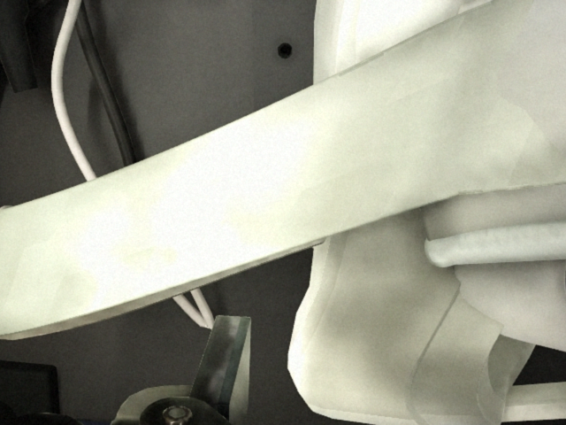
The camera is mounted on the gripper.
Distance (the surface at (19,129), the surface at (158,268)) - 162 millimeters.
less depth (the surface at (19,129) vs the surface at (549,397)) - The surface at (549,397).
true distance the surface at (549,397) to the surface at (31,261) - 158 millimeters.
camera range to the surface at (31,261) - 216 millimeters.
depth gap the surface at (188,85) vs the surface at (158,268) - 109 millimeters.
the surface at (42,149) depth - 328 millimeters.
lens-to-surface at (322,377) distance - 205 millimeters.
